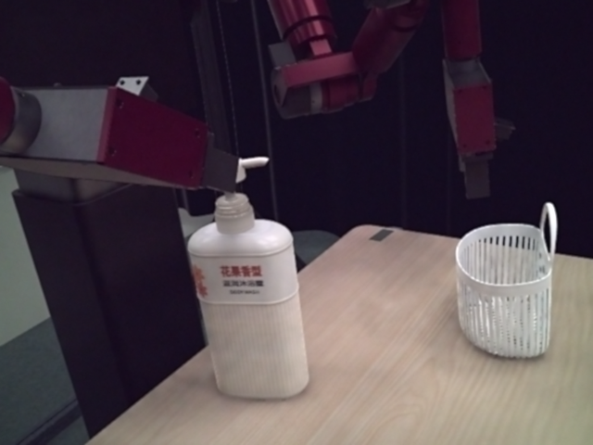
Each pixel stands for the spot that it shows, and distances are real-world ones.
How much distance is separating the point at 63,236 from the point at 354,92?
0.466m

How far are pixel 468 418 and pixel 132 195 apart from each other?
19.76 inches

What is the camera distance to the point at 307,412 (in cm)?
58.1

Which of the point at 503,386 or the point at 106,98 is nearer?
the point at 106,98

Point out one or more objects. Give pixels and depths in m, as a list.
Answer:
- white plastic slotted basket (508, 315): 0.687 m

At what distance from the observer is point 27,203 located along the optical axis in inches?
31.65

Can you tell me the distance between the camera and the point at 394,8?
73.5 cm

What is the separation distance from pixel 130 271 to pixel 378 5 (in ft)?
1.533

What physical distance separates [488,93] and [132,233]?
1.602ft

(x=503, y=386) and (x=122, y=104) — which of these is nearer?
(x=122, y=104)

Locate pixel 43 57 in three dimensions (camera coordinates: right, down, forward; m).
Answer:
(-0.280, -0.183, 0.662)

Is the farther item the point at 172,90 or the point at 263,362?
the point at 172,90

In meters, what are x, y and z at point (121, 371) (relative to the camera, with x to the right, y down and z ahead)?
(-0.245, 0.209, 0.840)

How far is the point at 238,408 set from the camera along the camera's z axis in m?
0.597

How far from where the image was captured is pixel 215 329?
1.914ft

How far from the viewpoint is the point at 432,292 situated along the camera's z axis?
75.7cm

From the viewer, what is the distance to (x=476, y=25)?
722 millimetres

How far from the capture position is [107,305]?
0.799 meters
